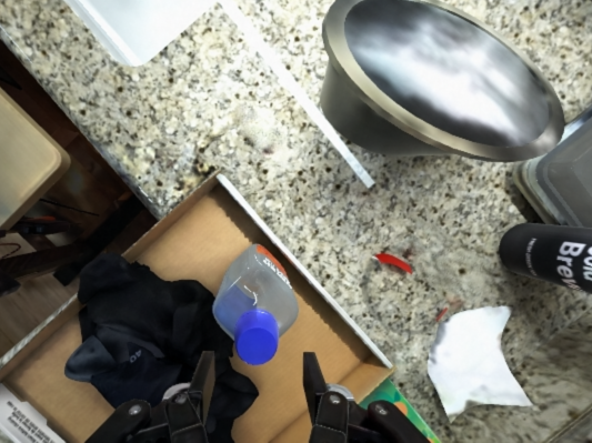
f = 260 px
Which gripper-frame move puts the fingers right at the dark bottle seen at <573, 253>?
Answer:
Right: 32.7 cm, then up: 5.1 cm, then forward: 10.8 cm
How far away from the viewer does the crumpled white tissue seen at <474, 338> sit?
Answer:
35.2 cm
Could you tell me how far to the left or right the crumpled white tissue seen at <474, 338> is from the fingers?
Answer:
Right: 29.1 cm
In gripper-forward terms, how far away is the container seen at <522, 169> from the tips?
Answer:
17.4 cm
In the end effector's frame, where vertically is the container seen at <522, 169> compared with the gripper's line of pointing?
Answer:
Up: 14.7 cm
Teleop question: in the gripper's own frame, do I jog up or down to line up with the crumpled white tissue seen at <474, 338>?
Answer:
Down
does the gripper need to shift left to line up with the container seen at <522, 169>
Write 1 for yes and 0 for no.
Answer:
0
